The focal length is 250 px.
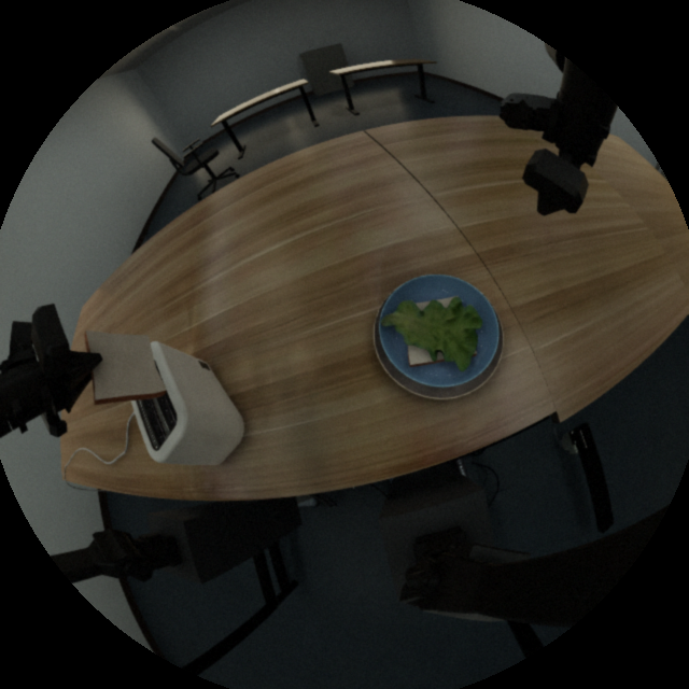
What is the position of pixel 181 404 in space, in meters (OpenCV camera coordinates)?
(-0.236, 0.086, 0.302)

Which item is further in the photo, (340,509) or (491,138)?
(340,509)

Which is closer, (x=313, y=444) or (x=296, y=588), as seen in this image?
(x=313, y=444)

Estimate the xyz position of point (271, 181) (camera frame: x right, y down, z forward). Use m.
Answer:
(-0.258, -0.580, 0.733)

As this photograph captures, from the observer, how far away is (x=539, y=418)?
12.06 inches

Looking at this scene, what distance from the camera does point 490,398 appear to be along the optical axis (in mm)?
342

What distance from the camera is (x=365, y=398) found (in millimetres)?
395

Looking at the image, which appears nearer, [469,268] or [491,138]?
[469,268]

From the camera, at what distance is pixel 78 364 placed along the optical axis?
16.7 cm

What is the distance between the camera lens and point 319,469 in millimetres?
369

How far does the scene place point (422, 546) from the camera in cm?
21.5

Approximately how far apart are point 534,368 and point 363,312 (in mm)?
324

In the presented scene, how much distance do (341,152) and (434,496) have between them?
99.8 centimetres

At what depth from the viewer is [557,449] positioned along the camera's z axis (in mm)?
805

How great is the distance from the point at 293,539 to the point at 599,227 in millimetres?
1710

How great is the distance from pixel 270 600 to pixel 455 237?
1.432m

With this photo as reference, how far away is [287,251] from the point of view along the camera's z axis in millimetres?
561
